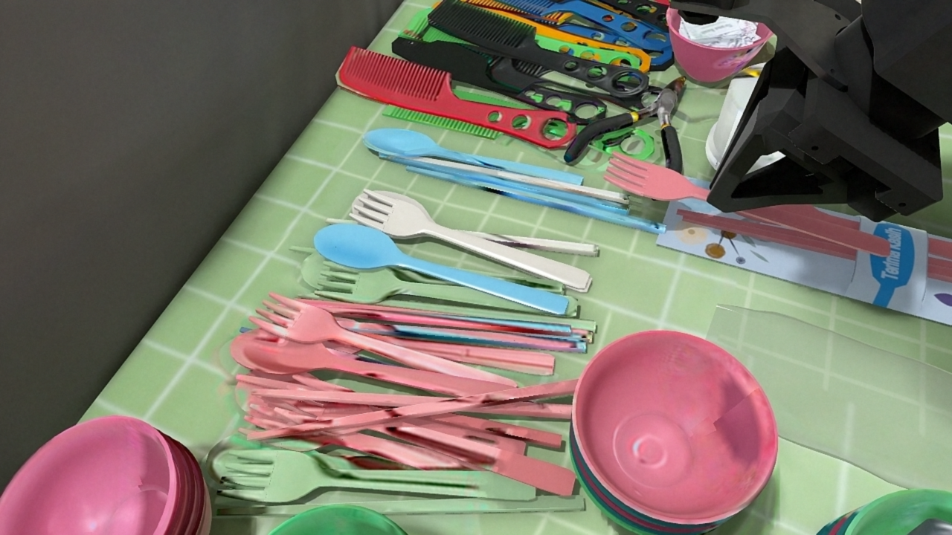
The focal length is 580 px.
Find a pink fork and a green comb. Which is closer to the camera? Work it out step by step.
Pink fork: at (656, 180), depth ≈ 34.3 cm
Green comb: at (574, 47), depth ≈ 47.0 cm
Comparison: 34.3 < 47.0
Closer to the camera: pink fork
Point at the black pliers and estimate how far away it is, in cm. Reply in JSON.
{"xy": [660, 108], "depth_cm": 41.7}
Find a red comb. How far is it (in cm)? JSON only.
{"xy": [382, 69], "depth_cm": 47.6}
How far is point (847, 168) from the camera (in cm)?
25.8
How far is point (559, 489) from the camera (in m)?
0.275
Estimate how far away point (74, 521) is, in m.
0.264
